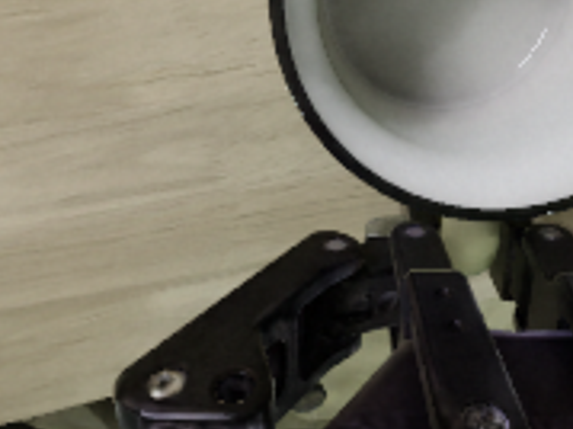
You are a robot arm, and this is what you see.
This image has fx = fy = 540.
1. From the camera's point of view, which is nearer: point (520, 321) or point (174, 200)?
point (520, 321)
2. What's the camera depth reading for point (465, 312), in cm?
9.0cm
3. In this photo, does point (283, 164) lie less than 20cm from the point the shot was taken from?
nope
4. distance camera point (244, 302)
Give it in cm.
10.3cm
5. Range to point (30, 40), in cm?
18.9cm
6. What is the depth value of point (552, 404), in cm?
8.0cm
